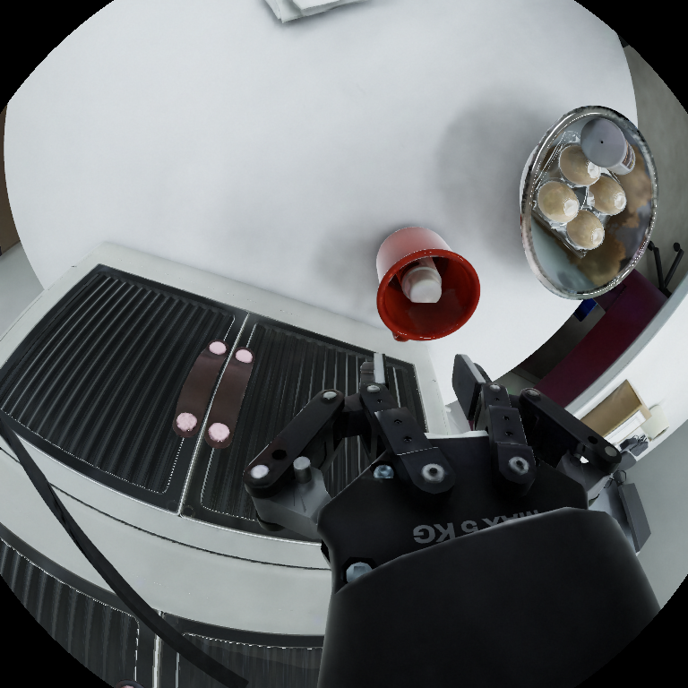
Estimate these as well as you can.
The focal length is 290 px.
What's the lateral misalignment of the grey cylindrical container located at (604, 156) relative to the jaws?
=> 16.4 cm to the right or so.
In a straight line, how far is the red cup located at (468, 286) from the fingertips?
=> That's about 11.6 cm.
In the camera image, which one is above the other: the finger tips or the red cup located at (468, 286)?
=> The red cup located at (468, 286) appears above the finger tips in the camera image.
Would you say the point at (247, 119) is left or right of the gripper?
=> I'd say left.
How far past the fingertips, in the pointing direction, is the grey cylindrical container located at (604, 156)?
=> It's 3.2 cm.
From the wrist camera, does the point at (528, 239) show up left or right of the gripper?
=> Right!
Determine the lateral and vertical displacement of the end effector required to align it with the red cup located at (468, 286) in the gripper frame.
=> It's 6.1 cm to the right and 3.7 cm up in the gripper's frame.
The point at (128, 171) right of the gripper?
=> no
